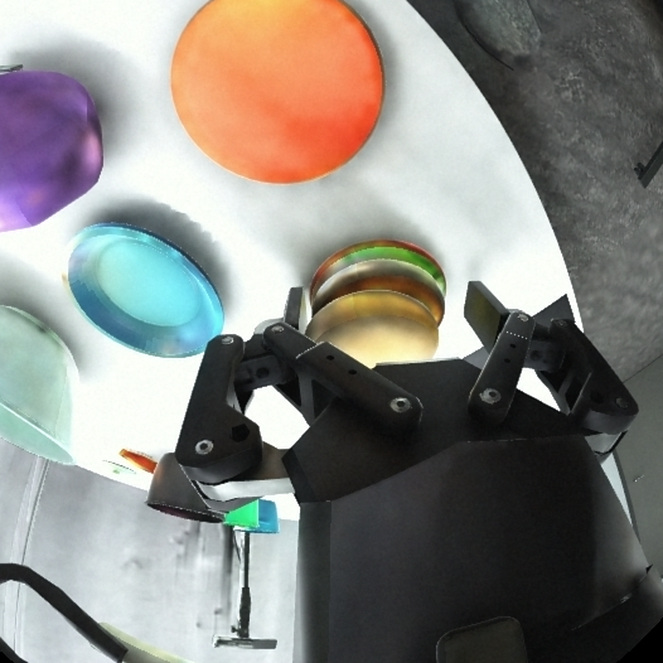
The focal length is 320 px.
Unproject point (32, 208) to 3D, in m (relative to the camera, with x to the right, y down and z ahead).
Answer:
(-0.095, -0.037, 0.065)

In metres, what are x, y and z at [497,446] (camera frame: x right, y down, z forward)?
(0.027, 0.019, 0.045)

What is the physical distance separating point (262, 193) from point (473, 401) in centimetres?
11.2

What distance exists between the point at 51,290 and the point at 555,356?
288mm

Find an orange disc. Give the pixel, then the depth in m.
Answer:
(298,61), 0.070 m

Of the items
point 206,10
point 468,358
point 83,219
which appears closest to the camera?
point 206,10

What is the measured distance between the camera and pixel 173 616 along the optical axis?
0.615m

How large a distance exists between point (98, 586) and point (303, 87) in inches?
43.62

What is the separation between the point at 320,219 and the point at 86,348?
0.702 ft

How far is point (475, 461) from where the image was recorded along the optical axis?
4.3 centimetres

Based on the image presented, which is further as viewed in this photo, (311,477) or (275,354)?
(275,354)

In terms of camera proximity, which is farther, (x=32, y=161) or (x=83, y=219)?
(x=83, y=219)

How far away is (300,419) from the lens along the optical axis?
29.7 centimetres

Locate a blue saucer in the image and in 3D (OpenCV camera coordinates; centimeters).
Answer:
(146, 298), at (-10.6, -1.8, 16.3)

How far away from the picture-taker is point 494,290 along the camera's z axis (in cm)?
17.7

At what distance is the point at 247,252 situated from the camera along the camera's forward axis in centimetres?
14.9

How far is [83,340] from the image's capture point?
0.198m

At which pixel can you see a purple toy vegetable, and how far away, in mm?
(34, 117), 51 mm

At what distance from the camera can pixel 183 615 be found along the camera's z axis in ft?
2.101

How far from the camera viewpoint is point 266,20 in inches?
2.29
